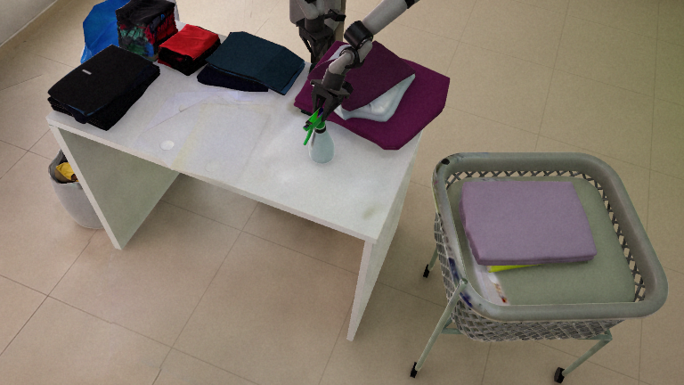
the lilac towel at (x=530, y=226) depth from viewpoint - 1.65m
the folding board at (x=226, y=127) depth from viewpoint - 1.76m
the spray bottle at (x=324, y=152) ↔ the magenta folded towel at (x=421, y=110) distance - 0.37m
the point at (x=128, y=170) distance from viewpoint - 2.23m
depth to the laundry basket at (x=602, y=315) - 1.52m
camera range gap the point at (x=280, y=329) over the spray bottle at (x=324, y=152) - 0.58m
